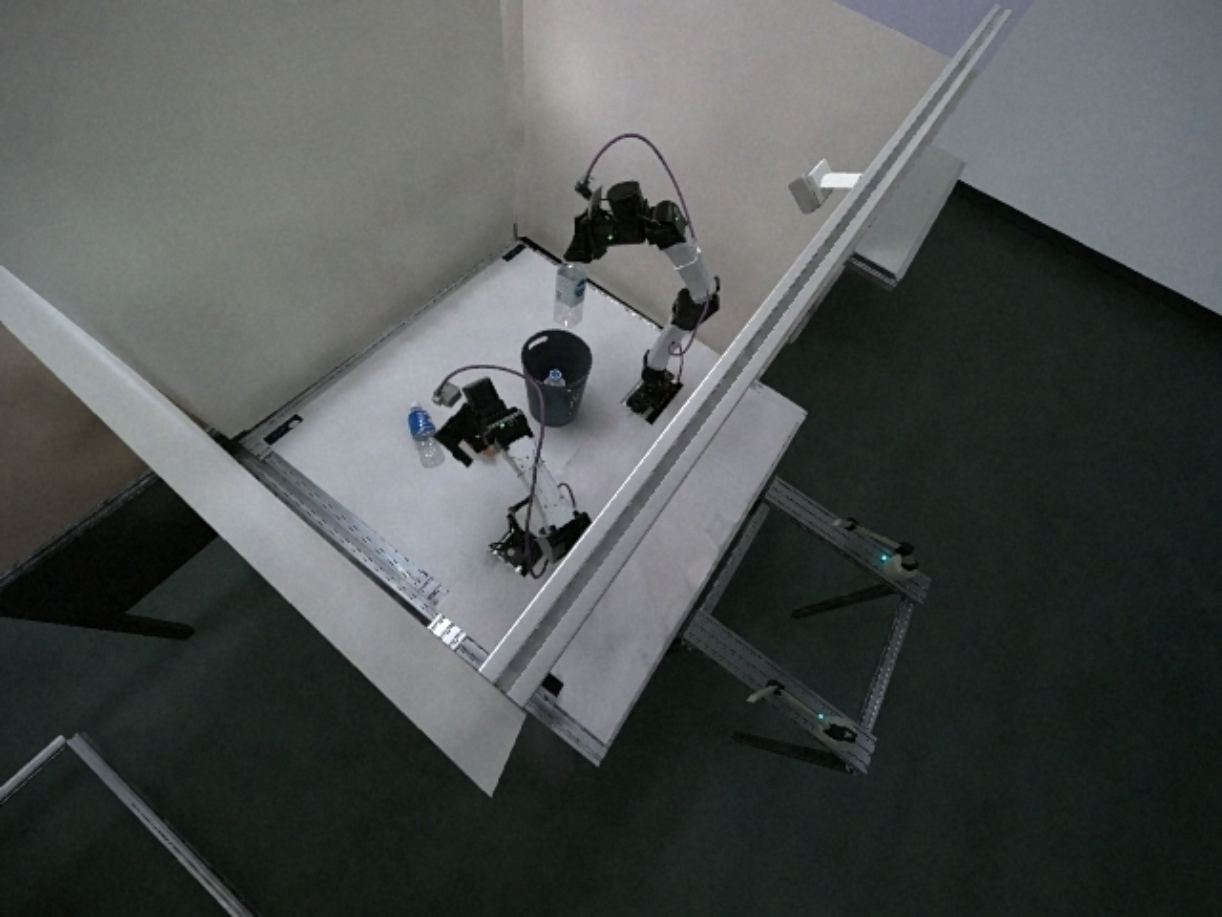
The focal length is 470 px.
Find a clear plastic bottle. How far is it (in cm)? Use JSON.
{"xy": [569, 308], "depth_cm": 118.6}
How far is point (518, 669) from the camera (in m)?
0.24
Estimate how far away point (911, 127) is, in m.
0.55
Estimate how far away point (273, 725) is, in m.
1.63
